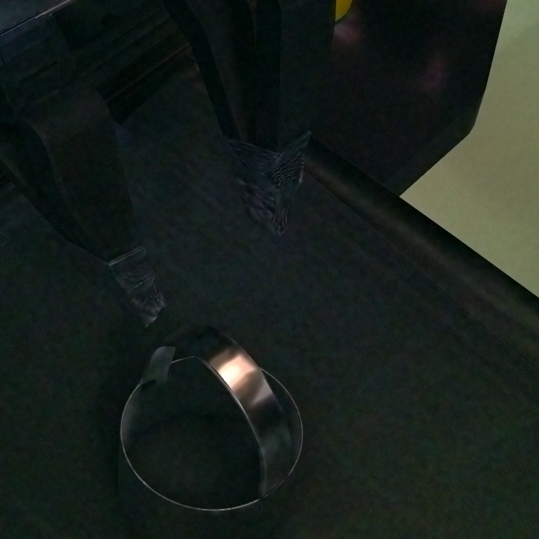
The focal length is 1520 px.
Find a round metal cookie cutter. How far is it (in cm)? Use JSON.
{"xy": [228, 381], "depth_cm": 42.6}
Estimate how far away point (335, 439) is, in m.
0.503
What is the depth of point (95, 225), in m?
0.372
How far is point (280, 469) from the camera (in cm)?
44.5
